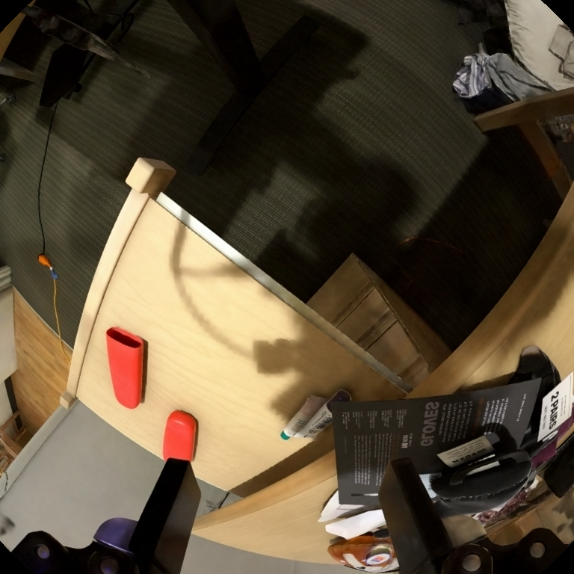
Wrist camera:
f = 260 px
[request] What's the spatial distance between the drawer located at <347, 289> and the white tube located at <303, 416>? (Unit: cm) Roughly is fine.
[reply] 45 centimetres
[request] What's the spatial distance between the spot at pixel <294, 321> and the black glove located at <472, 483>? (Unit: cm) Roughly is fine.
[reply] 20 centimetres
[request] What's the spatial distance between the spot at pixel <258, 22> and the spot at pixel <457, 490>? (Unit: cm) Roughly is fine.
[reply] 121 centimetres
